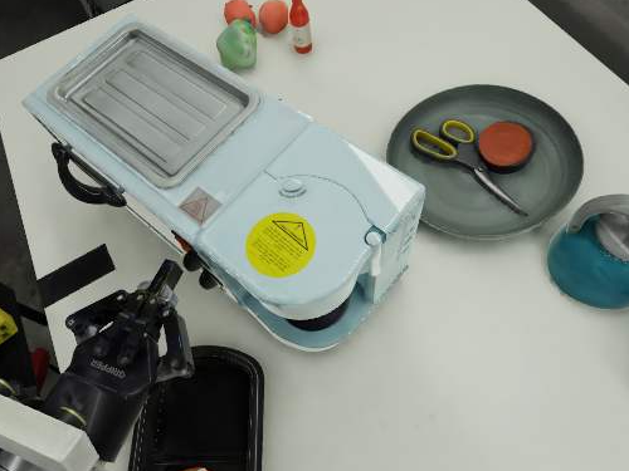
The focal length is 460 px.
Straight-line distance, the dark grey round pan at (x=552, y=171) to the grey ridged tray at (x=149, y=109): 53.3 centimeters.
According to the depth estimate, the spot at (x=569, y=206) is 63.3 centimeters from the camera.
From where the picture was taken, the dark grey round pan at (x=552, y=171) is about 65.1 centimeters away.
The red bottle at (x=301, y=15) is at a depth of 74.9 centimeters.
